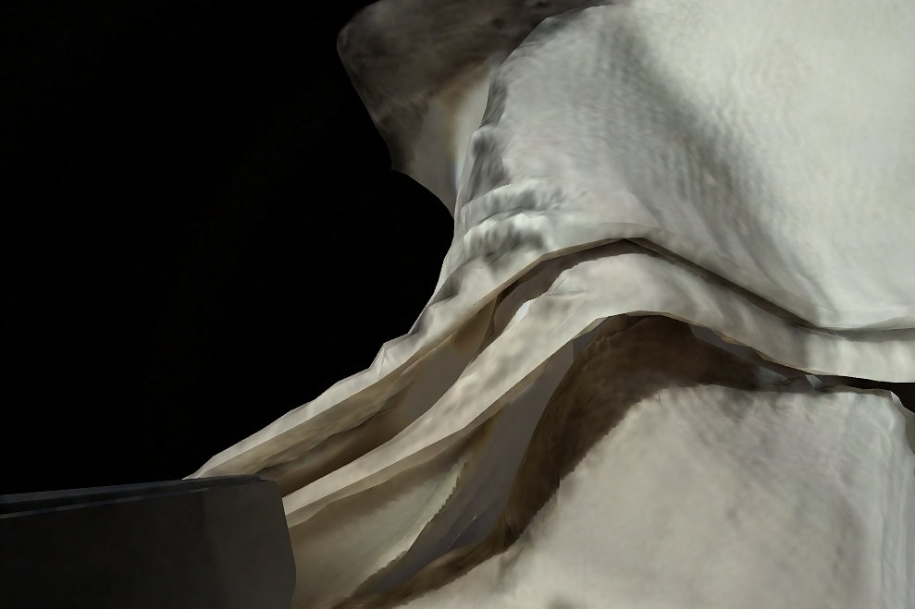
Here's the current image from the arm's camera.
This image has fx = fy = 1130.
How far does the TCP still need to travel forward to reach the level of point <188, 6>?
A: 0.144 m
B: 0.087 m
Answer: B
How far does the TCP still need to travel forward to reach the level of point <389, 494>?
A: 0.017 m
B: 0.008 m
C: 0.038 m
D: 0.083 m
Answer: C
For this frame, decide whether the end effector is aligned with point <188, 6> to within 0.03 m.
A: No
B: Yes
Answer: A
